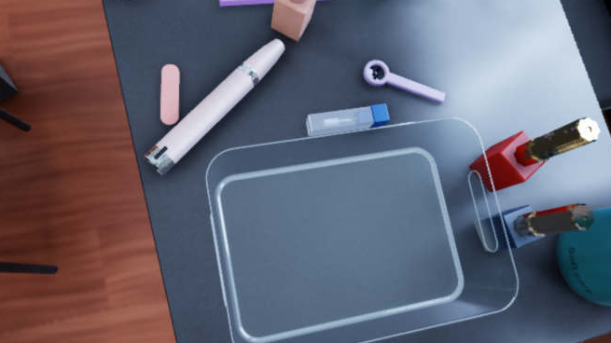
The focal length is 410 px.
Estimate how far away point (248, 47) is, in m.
0.34
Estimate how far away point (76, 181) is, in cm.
101.2
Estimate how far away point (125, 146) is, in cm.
104.2
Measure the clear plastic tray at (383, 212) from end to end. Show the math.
Physical span ≈ 19.2 cm
Edge pixels: (217, 263), (499, 206)
Span in the image = √((499 - 217)² + (263 - 206)²) = 288 px
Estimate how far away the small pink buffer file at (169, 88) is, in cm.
33.5
